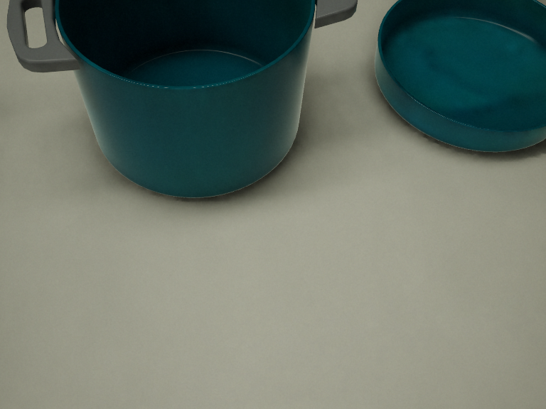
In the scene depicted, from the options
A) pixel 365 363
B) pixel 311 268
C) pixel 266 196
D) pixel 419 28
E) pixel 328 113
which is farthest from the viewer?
pixel 419 28

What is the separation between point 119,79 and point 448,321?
6.80 inches

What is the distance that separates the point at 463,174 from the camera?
1.065 feet

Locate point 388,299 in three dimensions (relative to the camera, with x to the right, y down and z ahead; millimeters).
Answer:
(52, 43, 283)

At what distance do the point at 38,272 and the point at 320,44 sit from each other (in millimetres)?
205

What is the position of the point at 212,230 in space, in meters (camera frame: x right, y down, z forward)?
(-0.029, 0.012, 0.300)

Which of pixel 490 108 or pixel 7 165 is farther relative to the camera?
pixel 490 108

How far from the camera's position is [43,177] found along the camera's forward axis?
0.314 meters

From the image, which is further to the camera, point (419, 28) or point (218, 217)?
point (419, 28)

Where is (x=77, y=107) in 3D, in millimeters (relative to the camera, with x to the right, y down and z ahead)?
(-106, -52, 340)

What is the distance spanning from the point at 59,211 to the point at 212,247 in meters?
0.077

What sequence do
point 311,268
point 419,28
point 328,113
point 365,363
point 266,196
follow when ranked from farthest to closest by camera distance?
1. point 419,28
2. point 328,113
3. point 266,196
4. point 311,268
5. point 365,363

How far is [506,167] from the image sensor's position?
0.328 metres

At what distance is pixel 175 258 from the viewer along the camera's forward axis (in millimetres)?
291

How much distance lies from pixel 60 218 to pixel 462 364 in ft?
0.638

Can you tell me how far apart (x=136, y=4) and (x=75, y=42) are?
0.170 feet

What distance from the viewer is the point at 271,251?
0.967 ft

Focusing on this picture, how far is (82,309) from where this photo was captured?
275 mm

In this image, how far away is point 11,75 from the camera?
1.155 ft

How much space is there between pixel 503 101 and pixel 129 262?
221 millimetres

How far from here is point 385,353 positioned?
0.269 m

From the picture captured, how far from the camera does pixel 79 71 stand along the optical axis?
26.4cm

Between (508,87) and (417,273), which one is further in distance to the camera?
(508,87)
